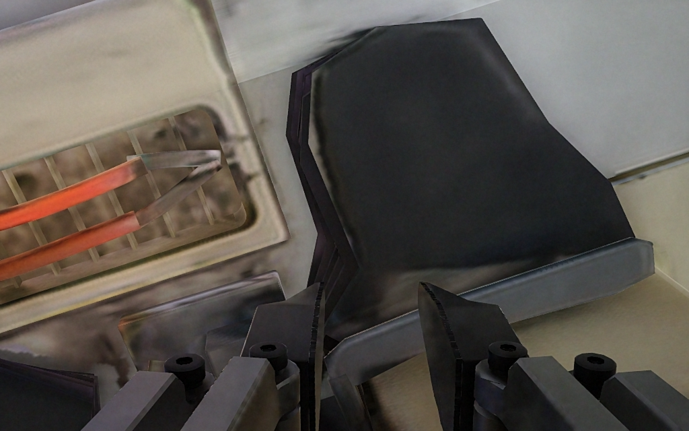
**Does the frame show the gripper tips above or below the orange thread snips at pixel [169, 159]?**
The gripper tips appear below the orange thread snips at pixel [169, 159] in the frame.

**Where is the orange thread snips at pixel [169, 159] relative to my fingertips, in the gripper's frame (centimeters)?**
The gripper should go 7.3 cm left, 2.2 cm up and 8.2 cm forward.

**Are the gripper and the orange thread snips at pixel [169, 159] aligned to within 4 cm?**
No.

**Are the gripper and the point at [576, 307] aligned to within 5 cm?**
No.

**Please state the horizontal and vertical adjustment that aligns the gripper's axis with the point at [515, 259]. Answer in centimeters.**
Aligning the claw with the point at [515, 259] in the end effector's frame takes 6.0 cm right and 1.8 cm down.

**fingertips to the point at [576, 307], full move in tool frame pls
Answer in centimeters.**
In the end effector's own frame, reaching the point at [576, 307] takes a move of 8.5 cm right, 3.7 cm down and 8.1 cm forward.

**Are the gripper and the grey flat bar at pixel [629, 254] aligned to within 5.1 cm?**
No.

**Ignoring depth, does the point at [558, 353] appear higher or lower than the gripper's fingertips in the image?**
In the image, the point at [558, 353] appears lower than the gripper's fingertips.

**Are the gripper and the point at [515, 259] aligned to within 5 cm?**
No.

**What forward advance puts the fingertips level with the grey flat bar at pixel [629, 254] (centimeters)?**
About 6.0 cm.

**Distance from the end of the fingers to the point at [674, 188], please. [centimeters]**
I'd put it at 17.4 cm.

